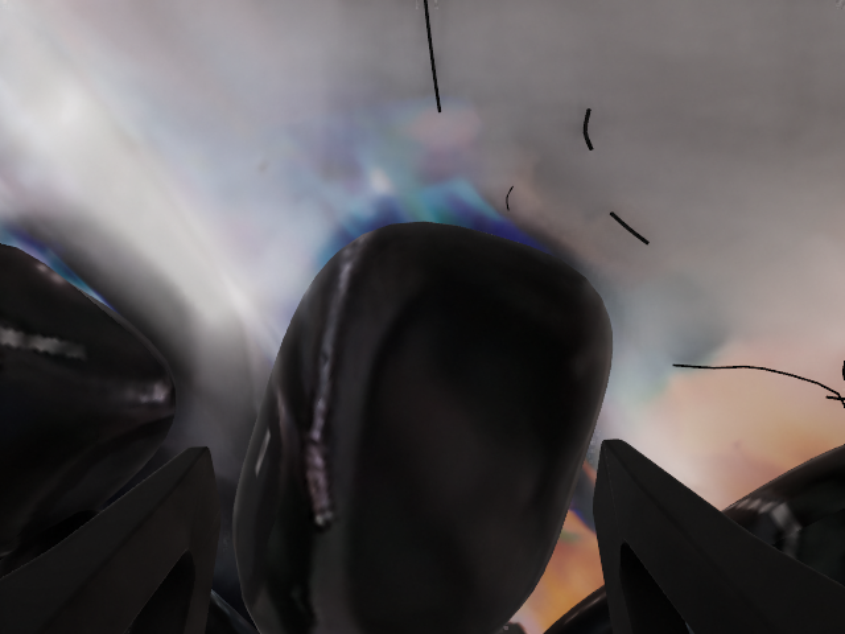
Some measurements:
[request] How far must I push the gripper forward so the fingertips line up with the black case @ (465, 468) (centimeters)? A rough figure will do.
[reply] 5
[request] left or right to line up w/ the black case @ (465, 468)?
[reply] right
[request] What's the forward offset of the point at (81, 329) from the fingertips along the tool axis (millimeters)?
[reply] 74
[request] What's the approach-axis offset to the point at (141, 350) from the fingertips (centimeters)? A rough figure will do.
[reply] 8
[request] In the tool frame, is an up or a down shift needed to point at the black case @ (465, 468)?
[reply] down
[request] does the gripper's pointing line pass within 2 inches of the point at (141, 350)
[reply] no
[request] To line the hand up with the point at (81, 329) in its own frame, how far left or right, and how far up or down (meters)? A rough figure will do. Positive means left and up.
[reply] [0.08, -0.02]
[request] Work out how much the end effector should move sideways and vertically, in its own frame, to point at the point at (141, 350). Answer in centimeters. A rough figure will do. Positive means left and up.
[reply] [7, -3]
